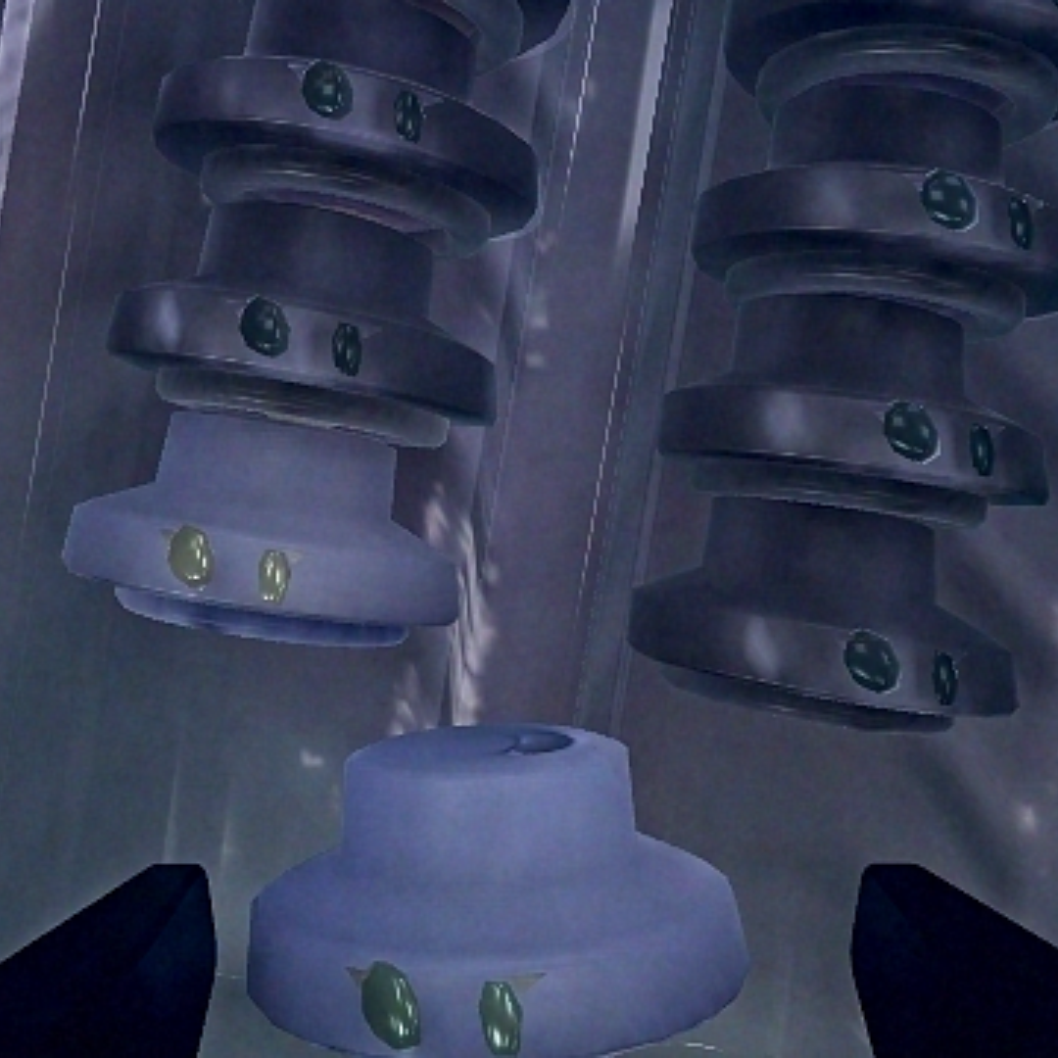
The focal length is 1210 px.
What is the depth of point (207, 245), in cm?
11.9
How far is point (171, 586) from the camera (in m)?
0.105
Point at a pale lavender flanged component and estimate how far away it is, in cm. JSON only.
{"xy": [477, 853], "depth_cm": 8.7}
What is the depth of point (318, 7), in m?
0.114
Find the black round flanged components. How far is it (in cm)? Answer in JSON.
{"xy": [865, 656], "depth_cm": 10.4}
